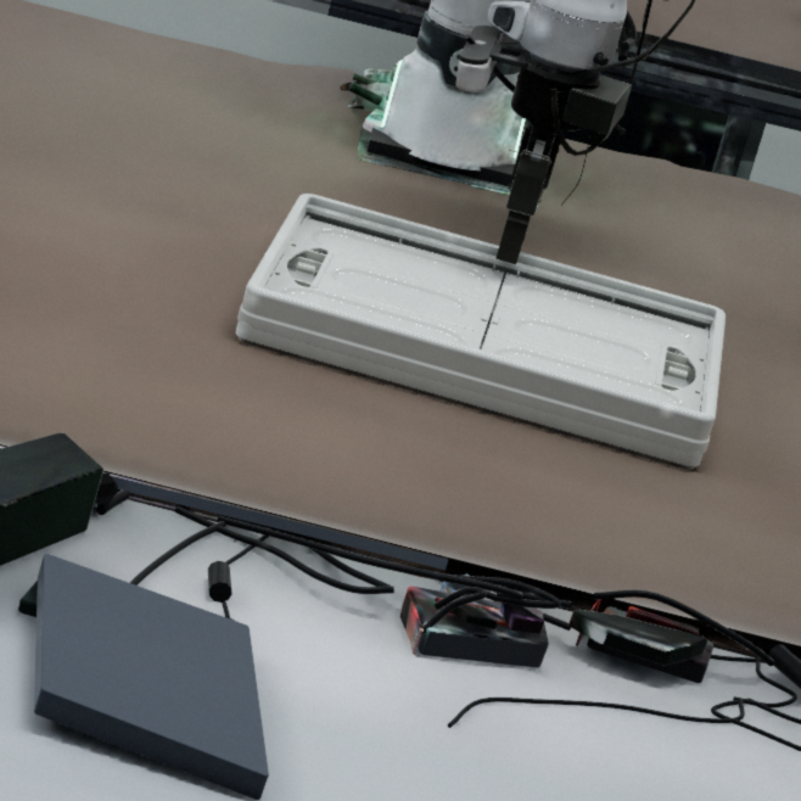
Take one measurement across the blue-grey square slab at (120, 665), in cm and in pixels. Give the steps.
Real span ~ 15.7 cm
Opposite edges: (36, 635), (260, 715)
Span in pixels = sqrt((260 - 36)**2 + (715 - 635)**2) = 238 px
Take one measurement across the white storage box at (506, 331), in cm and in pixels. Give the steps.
Real span ~ 42.7 cm
Opposite edges: (260, 262), (718, 392)
Span in pixels = sqrt((718 - 260)**2 + (392 - 262)**2) = 476 px
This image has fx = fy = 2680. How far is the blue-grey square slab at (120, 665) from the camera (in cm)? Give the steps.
Distance from the camera = focal length * real span / span in pixels = 2680 * 15.7 / 238 = 176.8 cm
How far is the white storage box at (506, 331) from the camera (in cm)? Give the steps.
Distance from the camera = focal length * real span / span in pixels = 2680 * 42.7 / 476 = 240.4 cm
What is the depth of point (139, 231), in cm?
255.0
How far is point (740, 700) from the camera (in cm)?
195.2
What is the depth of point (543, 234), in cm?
278.6
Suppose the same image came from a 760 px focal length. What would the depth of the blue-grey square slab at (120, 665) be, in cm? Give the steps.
Distance from the camera = focal length * real span / span in pixels = 760 * 15.7 / 238 = 50.1 cm
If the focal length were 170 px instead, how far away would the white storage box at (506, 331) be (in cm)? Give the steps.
Distance from the camera = focal length * real span / span in pixels = 170 * 42.7 / 476 = 15.3 cm
